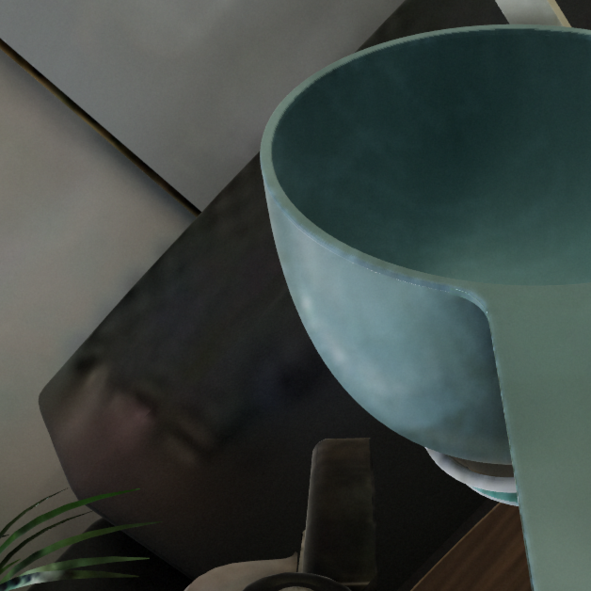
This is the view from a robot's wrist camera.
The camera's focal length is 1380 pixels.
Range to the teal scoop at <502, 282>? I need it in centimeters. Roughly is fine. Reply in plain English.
Relative to the camera, the teal scoop at <502, 282> sits at a depth of 29 centimetres.
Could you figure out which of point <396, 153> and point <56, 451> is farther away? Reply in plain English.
Seen from the camera, of point <396, 153> and point <56, 451> the further one is point <56, 451>.
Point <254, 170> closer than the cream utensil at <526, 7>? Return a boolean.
false
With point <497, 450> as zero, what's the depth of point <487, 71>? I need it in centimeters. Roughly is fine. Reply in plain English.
Point <487, 71> sits deeper in the scene than point <497, 450>, by 5 centimetres.
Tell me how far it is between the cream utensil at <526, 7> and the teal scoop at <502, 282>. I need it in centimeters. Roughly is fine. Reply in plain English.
Going straight from the cream utensil at <526, 7> to the teal scoop at <502, 282> covers 6 centimetres.
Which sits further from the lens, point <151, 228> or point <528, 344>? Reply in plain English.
Of point <528, 344> and point <151, 228>, the more distant from the viewpoint is point <151, 228>.
